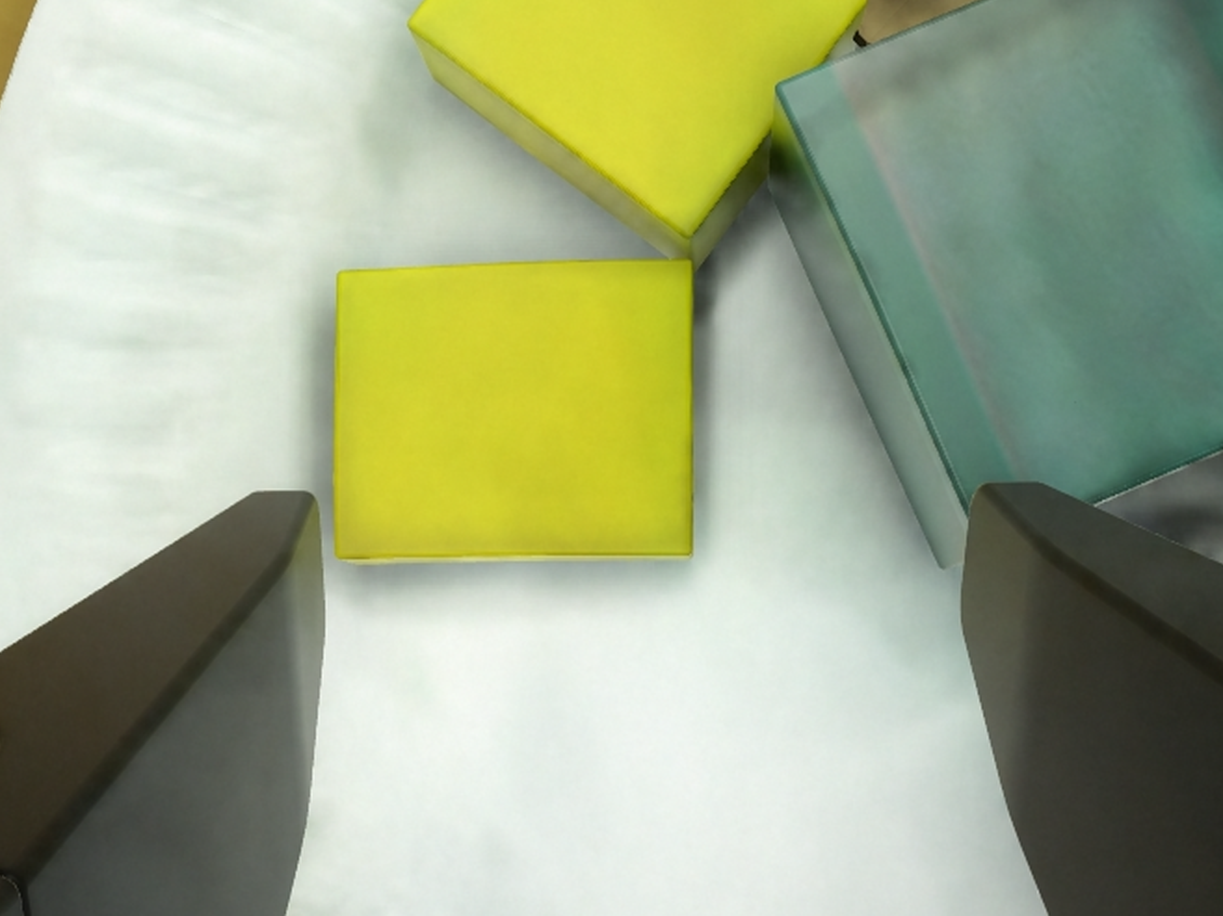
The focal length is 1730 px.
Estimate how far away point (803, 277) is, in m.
0.165
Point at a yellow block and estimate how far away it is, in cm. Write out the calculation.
Position in the image: (506, 383)
Endpoints: (334, 414), (693, 409)
Apparent size = √((693 − 334)² + (414 − 409)²) = 359 px
Real size ≈ 3.3 cm
Depth = focal length × real size ÷ apparent size = 1730 × 3.3 ÷ 359 = 15.9 cm
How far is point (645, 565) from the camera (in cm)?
16.5
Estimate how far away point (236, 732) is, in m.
0.086
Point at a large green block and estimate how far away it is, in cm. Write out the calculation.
Position in the image: (1071, 158)
Endpoints: (976, 0), (1178, 471)
Apparent size = √((1178 − 976)² + (471 − 0)²) = 512 px
Real size ≈ 4.0 cm
Depth = focal length × real size ÷ apparent size = 1730 × 4.0 ÷ 512 = 13.5 cm
